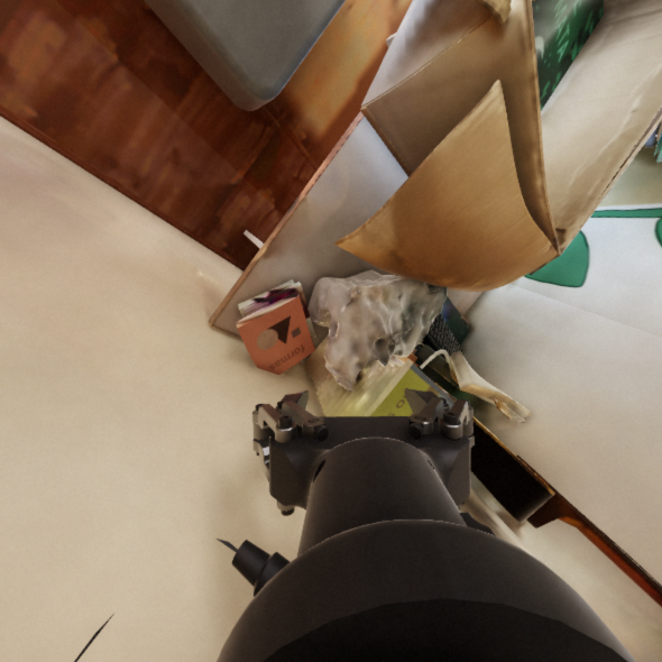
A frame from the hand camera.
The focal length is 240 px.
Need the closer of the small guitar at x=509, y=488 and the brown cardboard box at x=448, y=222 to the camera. The brown cardboard box
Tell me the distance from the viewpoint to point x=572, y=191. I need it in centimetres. 34.0 cm
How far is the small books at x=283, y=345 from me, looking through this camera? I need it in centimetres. 34.8 cm
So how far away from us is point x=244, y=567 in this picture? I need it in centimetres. 6.5 cm
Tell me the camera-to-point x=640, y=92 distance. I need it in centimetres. 30.8 cm
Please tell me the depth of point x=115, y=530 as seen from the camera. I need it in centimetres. 12.0 cm
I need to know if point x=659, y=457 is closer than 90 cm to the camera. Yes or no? Yes
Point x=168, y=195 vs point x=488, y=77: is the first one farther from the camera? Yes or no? Yes
